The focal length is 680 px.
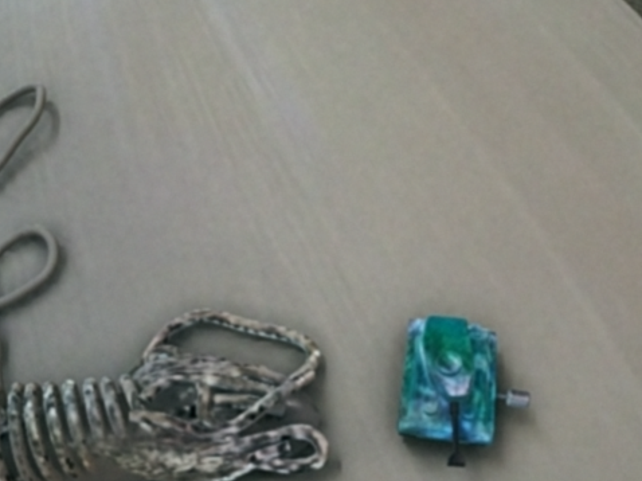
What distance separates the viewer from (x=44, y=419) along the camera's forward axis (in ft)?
0.73

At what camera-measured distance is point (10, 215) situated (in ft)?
1.02

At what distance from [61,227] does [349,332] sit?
0.476 ft

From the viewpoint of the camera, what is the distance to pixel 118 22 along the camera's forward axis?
39.8 centimetres

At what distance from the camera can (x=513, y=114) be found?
13.72 inches

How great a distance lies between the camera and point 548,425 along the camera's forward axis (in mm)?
249

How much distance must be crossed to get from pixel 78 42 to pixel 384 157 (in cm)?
20.5

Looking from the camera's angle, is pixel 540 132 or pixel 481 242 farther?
pixel 540 132

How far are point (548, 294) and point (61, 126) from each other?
0.853 feet

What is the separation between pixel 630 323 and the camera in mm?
275

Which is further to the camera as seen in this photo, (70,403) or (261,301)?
(261,301)

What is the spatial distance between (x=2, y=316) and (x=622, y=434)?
26.9 centimetres

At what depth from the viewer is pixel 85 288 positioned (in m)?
0.29

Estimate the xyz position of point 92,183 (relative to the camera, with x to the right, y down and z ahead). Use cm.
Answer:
(-11.2, -3.0, 32.1)

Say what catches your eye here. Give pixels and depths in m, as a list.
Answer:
- small green toy tank (438,356): 0.234 m

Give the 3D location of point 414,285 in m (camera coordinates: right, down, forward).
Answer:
(0.040, 0.019, 0.286)

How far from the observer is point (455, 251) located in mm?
296
